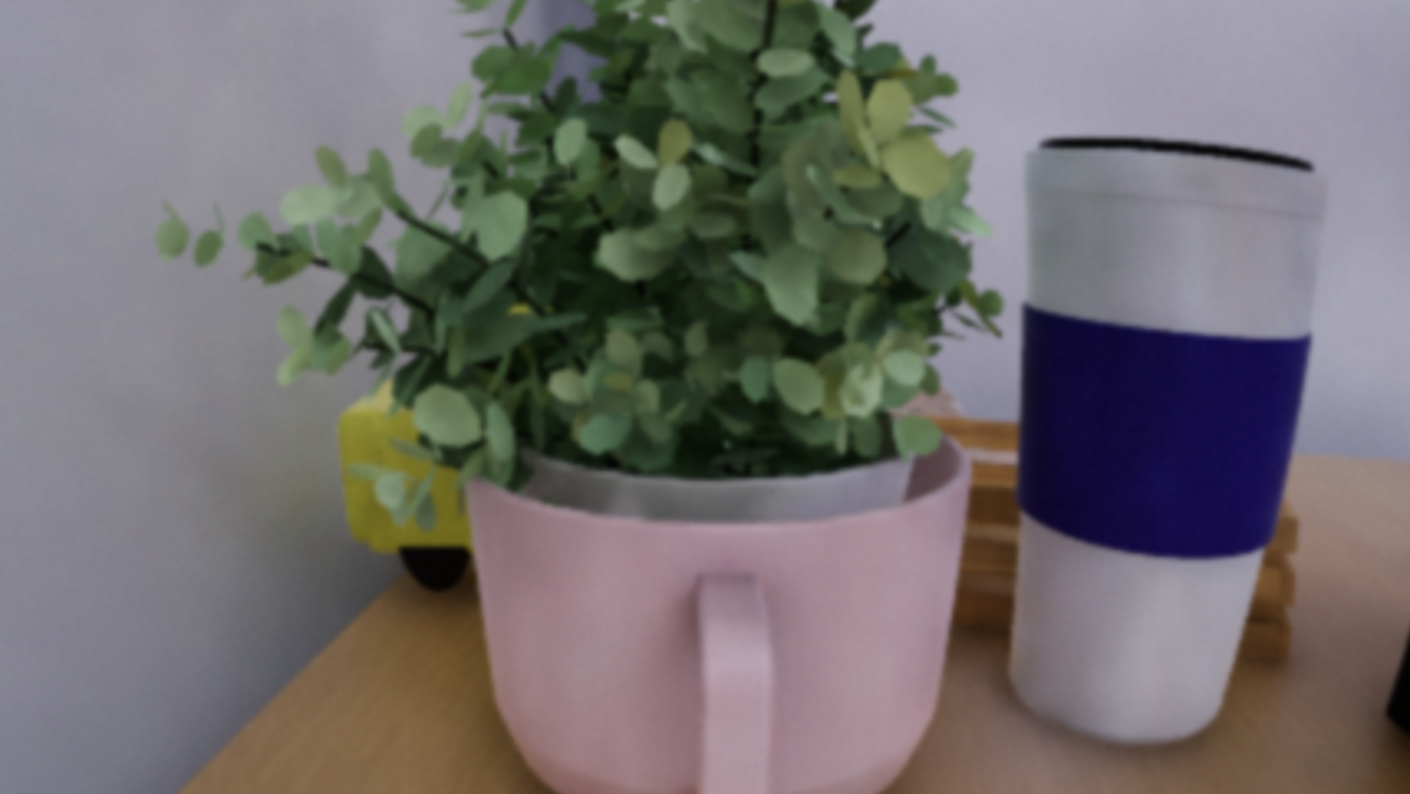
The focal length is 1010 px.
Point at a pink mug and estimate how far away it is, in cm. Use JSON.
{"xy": [617, 709], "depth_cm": 21.0}
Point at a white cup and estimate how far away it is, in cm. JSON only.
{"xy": [1128, 413], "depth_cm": 22.5}
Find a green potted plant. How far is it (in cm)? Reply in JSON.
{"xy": [660, 370], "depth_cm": 20.0}
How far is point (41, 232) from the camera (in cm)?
24.5
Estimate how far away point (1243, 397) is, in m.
0.213
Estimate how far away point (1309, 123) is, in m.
0.543
